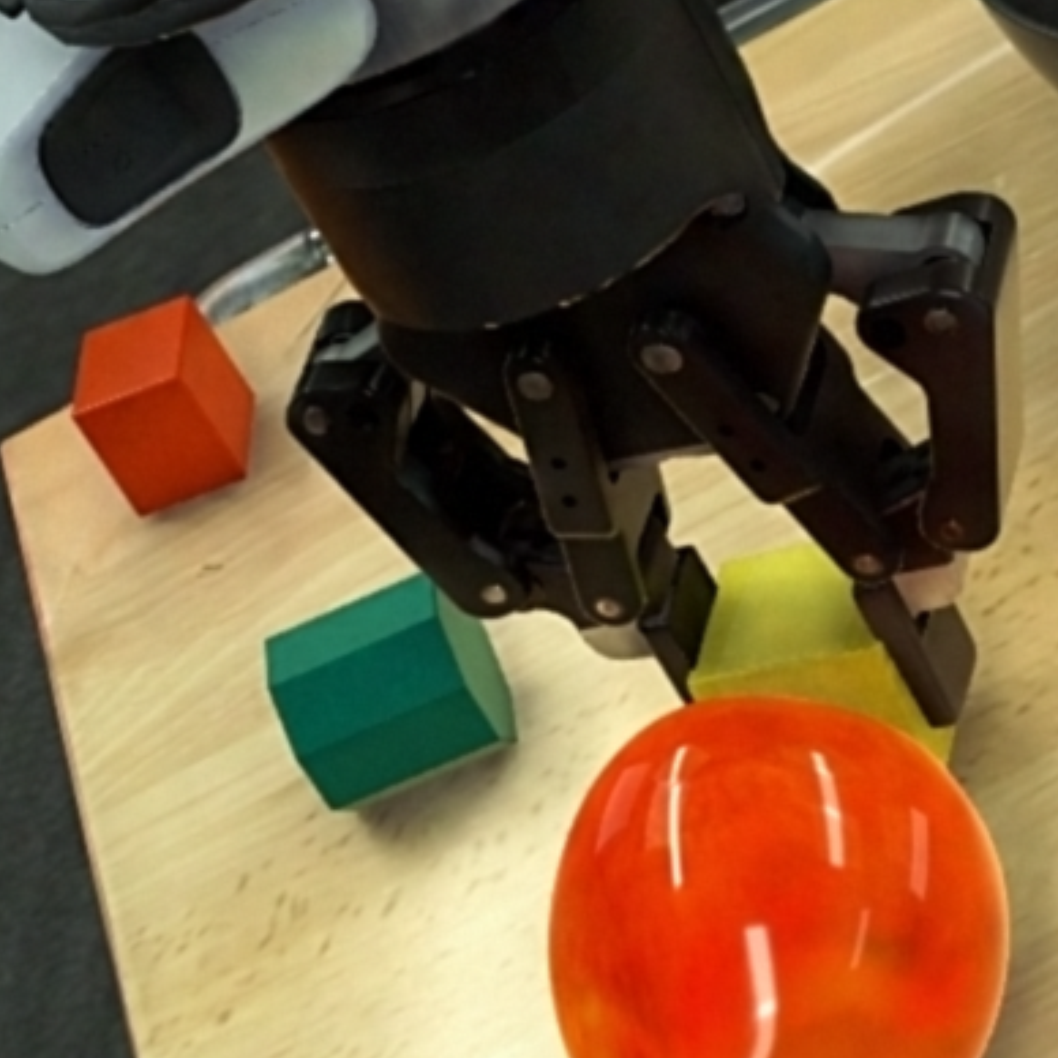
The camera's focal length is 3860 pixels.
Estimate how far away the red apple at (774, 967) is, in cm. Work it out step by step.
Real size ~ 7.5 cm
Edge pixels: (551, 905), (991, 1028)
Apparent size = sqrt((991 - 551)**2 + (1028 - 905)**2) = 457 px
Distance from the camera = focal length * real size / apparent size = 3860 * 7.5 / 457 = 63.3 cm
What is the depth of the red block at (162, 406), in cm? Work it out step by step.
Real size ~ 4.4 cm
Edge pixels: (129, 316), (196, 495)
Apparent size = sqrt((196 - 129)**2 + (495 - 316)**2) = 191 px
Distance from the camera = focal length * real size / apparent size = 3860 * 4.4 / 191 = 88.9 cm
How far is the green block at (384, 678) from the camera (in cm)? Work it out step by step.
Real size ~ 3.8 cm
Edge pixels: (351, 602), (427, 779)
Apparent size = sqrt((427 - 351)**2 + (779 - 602)**2) = 193 px
Distance from the camera = focal length * real size / apparent size = 3860 * 3.8 / 193 = 76.0 cm
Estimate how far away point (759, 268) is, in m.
0.64
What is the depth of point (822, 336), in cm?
67.6
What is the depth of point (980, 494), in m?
0.66
